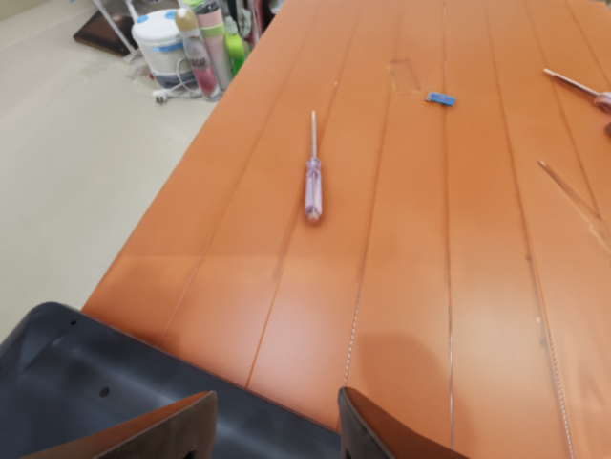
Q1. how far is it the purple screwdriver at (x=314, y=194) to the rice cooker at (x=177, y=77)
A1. about 101.8 centimeters

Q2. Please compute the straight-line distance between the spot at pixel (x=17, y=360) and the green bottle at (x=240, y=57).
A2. about 99.4 centimeters

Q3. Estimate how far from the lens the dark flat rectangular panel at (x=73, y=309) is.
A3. about 15.2 centimeters

